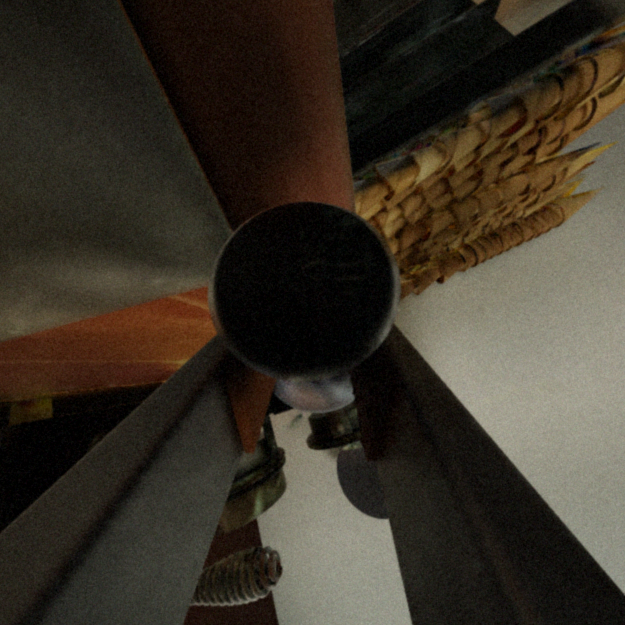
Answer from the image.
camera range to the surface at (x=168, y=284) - 94 mm.
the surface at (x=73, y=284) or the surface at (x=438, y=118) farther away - The surface at (x=438, y=118).
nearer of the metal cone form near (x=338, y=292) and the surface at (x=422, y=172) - The metal cone form near (x=338, y=292).
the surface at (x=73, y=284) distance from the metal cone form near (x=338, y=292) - 105 mm.
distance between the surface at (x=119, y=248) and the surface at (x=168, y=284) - 26 mm.
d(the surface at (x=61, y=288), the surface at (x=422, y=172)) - 473 mm.
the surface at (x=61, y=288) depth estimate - 76 mm.
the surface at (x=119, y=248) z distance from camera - 69 mm.
